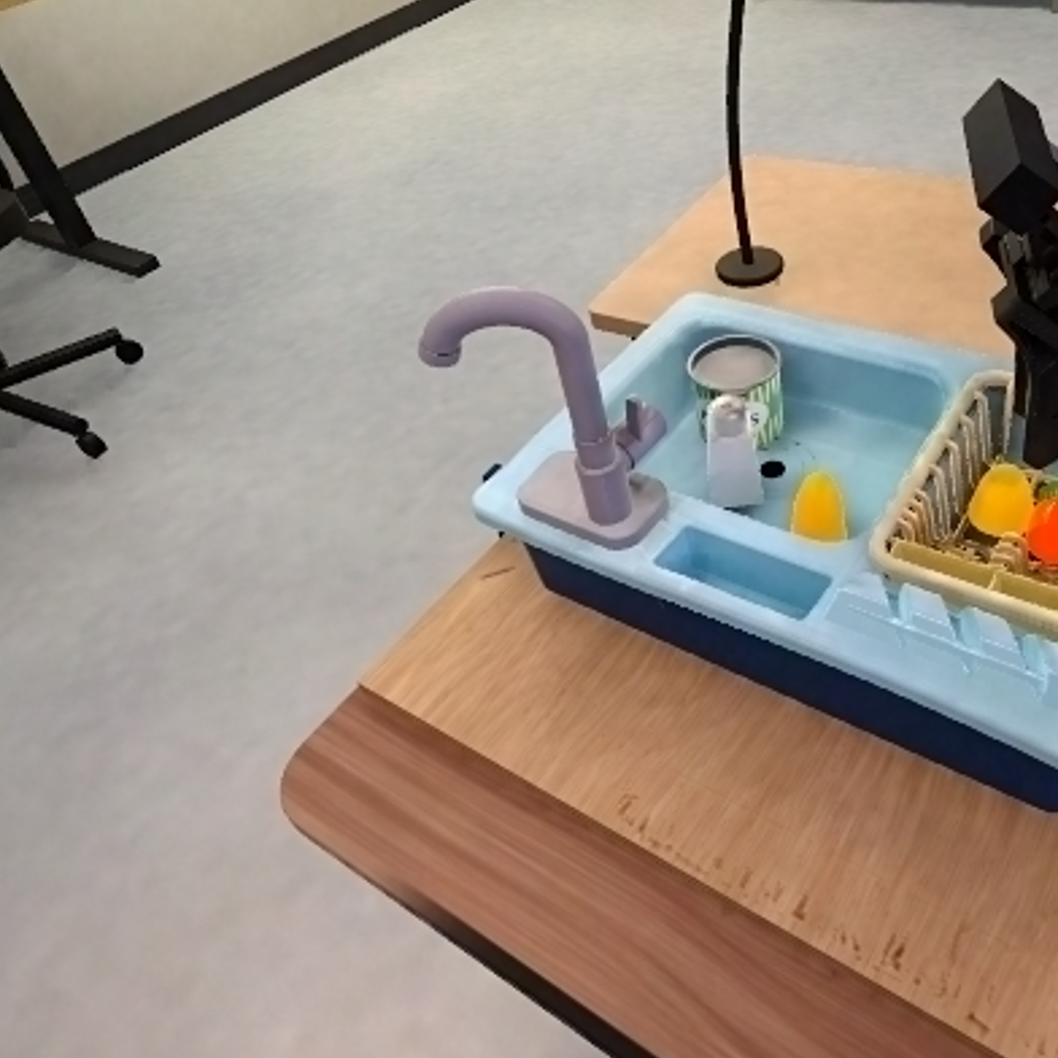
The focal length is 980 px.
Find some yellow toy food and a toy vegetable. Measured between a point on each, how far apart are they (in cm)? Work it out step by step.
Yellow toy food: pixel (986, 508), depth: about 58.3 cm
Toy vegetable: pixel (1056, 543), depth: about 55.3 cm
Gap across the image: about 3.5 cm
Depth gap = 58.3 - 55.3 = 3.0 cm
Distance = sqrt(gap across the image^2 + depth gap^2) = sqrt(3.5^2 + 3.0^2) = 4.6 cm
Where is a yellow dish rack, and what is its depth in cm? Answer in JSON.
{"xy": [1051, 600], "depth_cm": 49.8}
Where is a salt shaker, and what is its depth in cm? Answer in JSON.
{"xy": [727, 419], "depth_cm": 60.7}
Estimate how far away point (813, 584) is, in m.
0.535
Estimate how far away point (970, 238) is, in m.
1.015
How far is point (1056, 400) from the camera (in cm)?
50.3
